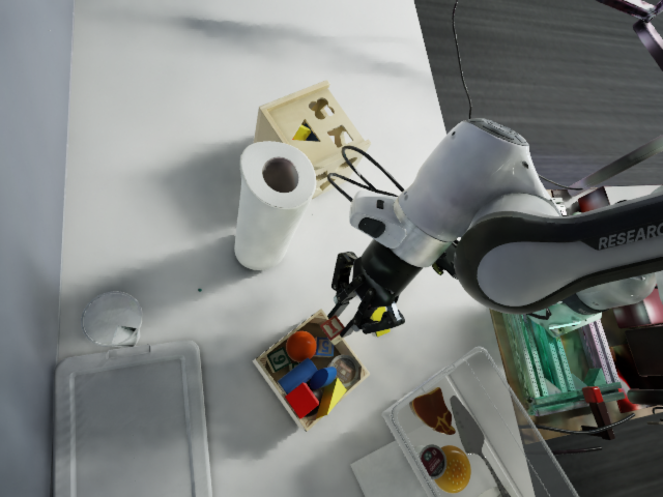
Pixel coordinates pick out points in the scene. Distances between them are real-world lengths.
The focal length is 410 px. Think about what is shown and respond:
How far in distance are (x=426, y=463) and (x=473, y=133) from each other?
1.681 feet

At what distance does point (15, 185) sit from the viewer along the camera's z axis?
0.502 metres

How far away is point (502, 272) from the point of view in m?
0.357

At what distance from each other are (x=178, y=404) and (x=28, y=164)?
39.7 centimetres

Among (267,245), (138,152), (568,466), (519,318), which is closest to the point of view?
(267,245)

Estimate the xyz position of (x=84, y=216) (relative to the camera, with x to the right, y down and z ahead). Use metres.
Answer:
(-0.409, -0.052, 0.674)

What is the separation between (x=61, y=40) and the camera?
27.74 inches

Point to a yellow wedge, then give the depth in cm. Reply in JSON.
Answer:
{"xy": [335, 389], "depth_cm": 62.7}

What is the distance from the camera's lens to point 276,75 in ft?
2.819

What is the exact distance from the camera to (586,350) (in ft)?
3.241

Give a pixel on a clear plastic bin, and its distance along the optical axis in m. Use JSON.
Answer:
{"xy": [478, 371], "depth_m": 0.689}

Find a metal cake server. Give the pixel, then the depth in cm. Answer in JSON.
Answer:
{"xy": [477, 440], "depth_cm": 72.1}

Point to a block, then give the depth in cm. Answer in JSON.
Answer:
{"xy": [335, 338], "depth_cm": 61.1}

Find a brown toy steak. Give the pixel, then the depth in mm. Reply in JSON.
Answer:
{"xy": [427, 405], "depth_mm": 709}

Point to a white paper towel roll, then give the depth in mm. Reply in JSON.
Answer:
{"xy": [285, 194], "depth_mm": 472}

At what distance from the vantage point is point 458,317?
2.614ft

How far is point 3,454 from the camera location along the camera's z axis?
441mm

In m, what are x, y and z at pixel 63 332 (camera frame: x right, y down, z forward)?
(-0.405, 0.128, 0.615)

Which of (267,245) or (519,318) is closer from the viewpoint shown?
(267,245)

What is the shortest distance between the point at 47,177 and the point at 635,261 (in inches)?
28.90

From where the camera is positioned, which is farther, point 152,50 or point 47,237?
point 152,50

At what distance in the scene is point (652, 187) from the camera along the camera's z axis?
1094mm

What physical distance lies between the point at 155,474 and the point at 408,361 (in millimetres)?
439
